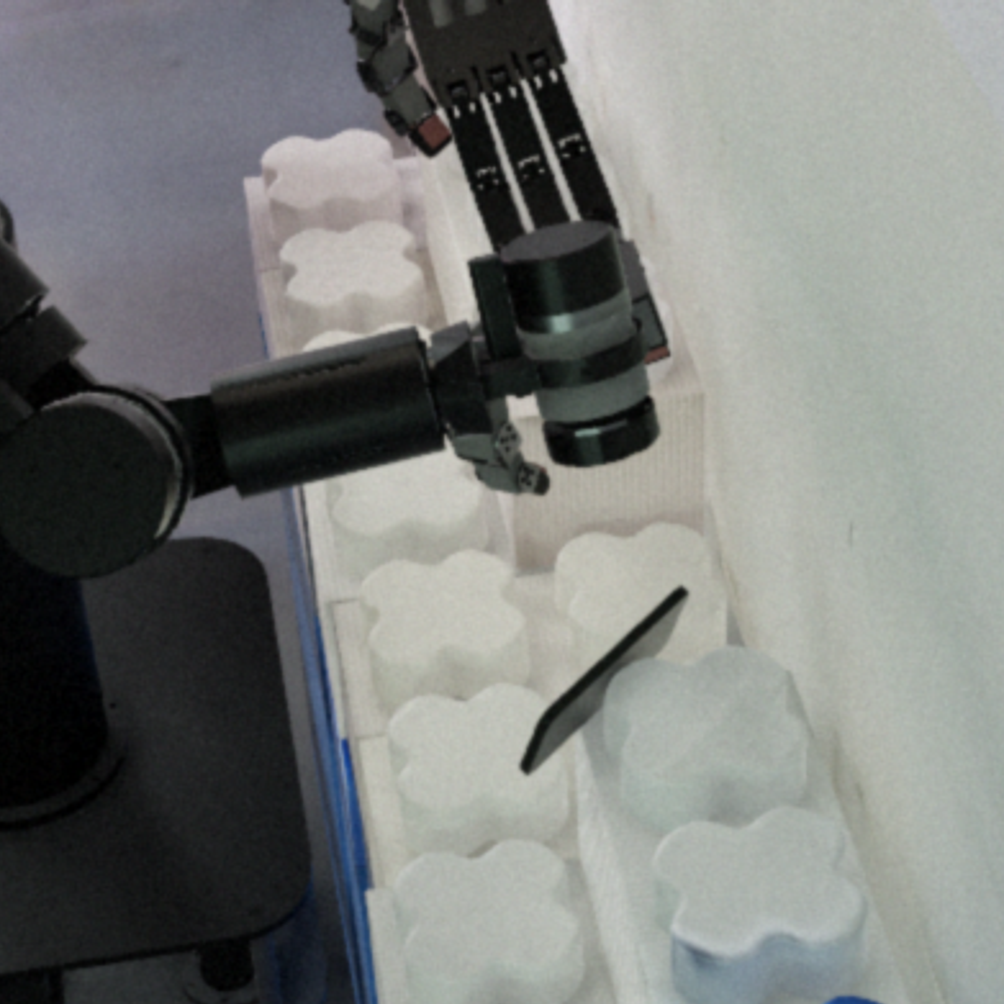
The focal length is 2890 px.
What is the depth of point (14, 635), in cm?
244.3
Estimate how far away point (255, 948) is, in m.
2.493
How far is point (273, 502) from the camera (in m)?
3.518
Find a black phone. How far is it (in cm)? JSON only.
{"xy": [589, 686], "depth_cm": 184.7}
